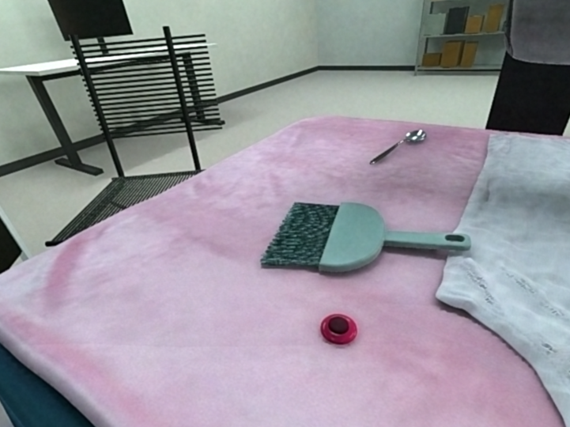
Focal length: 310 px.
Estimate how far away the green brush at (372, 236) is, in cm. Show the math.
Physical size ≈ 19.0 cm
Edge pixels: (275, 236), (470, 238)
Size in pixels = √((470 − 275)² + (238 − 236)²) = 195 px
Depth = focal length × physical size / size in pixels = 310 × 19.0 / 195 = 30.2 cm
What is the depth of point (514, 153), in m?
0.47
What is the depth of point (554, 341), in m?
0.21
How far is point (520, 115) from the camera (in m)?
0.66
